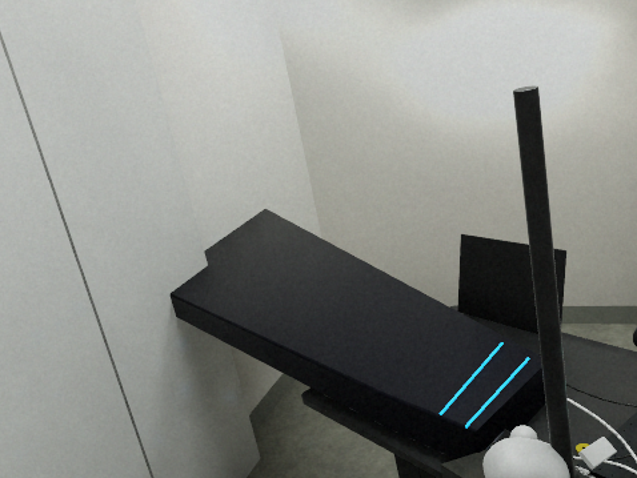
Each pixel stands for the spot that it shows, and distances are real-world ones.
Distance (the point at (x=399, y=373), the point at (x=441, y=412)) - 0.2 meters
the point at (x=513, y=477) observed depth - 1.0 meters
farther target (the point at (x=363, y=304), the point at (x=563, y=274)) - The point at (x=363, y=304)
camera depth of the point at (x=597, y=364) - 1.5 meters
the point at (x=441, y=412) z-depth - 1.3 meters
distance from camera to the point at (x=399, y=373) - 1.5 meters
